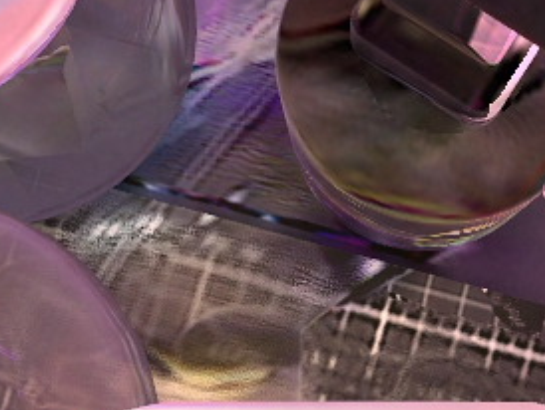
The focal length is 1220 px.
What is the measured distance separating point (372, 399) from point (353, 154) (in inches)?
3.64

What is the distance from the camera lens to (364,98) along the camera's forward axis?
0.26m

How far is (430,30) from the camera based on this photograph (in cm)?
23.2

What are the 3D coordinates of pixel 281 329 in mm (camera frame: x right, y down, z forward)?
(3, 33, 330)

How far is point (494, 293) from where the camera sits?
32.7cm

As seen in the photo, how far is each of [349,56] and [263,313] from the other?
3.72 inches

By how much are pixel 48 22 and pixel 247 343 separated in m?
0.13

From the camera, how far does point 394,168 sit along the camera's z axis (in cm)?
25.7

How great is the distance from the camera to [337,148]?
0.26 metres

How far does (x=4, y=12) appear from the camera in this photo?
22.8cm

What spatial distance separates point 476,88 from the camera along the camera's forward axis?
23.4 centimetres

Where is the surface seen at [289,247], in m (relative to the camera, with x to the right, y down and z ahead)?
(0.005, 0.011, 0.332)

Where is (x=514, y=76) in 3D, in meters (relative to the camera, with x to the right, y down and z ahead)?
(0.047, -0.025, 0.235)

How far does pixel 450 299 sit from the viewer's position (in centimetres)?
32.8

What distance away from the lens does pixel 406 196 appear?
0.842ft
